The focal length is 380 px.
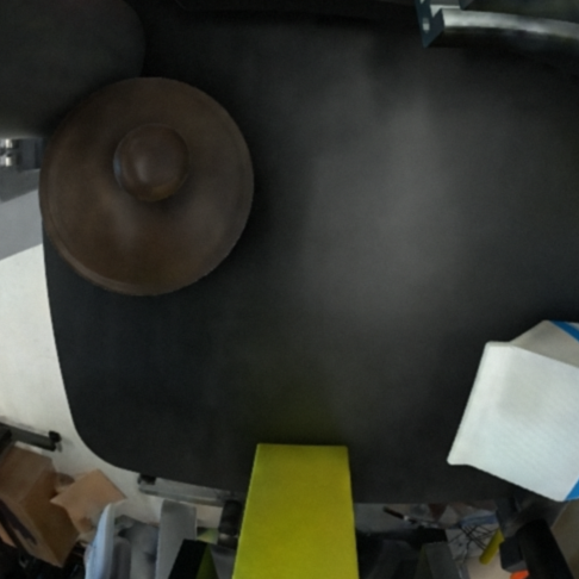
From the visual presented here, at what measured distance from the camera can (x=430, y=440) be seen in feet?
0.379

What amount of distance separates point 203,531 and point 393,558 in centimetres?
66.6

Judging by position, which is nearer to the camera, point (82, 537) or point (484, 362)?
point (484, 362)

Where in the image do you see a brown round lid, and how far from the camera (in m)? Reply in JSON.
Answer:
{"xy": [168, 150], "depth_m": 0.058}

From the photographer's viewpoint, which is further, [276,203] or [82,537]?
[82,537]

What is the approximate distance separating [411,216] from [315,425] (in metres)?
0.070

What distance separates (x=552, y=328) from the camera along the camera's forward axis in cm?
8.9

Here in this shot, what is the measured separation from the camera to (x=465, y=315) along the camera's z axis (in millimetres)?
100

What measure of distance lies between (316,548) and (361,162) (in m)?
0.097

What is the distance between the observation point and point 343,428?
0.379 feet

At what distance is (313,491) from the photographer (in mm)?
99

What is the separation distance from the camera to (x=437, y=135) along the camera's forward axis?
0.086 metres

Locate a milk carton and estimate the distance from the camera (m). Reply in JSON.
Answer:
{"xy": [541, 440], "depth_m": 0.074}

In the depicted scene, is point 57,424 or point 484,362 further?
point 57,424

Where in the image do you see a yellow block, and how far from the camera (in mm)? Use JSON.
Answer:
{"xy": [281, 541], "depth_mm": 82}

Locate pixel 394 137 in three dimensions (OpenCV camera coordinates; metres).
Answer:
(0.026, -0.038, 0.087)

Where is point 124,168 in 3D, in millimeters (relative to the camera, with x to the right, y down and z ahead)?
(-27, -19, 56)

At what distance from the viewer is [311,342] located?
0.106 m

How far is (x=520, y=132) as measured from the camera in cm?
8.3
